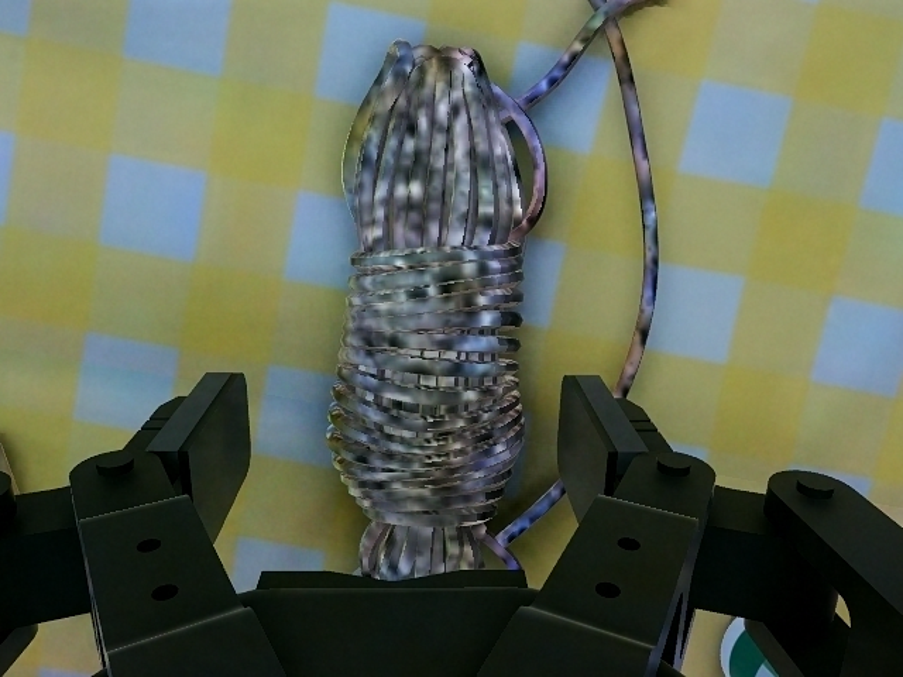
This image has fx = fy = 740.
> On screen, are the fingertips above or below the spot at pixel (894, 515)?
above
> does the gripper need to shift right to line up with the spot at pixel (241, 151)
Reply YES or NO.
NO
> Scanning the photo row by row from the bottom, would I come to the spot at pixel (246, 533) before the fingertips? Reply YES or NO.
YES
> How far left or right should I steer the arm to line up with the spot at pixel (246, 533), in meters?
0.05 meters to the left
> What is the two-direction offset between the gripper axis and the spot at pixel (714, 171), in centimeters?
9 centimeters to the right, then 4 centimeters up
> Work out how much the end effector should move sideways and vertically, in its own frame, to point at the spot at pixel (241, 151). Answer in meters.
0.05 meters to the left, then 0.05 meters up
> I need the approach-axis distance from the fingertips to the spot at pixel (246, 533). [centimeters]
6 centimeters
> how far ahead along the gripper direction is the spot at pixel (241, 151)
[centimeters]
8 centimeters
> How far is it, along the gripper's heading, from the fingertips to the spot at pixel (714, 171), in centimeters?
8 centimeters
